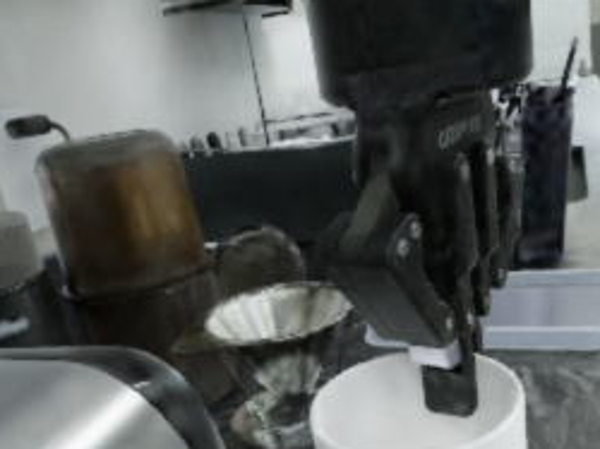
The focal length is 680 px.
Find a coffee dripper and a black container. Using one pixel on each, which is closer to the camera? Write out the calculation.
Coffee dripper: at (282, 366), depth ≈ 44.7 cm
Black container: at (548, 186), depth ≈ 67.1 cm
Comparison: 44.7 < 67.1
Closer to the camera: coffee dripper
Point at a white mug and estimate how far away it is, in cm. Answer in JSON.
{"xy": [373, 426], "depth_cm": 28.9}
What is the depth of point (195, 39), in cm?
95.5
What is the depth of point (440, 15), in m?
0.20
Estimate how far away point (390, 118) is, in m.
0.21
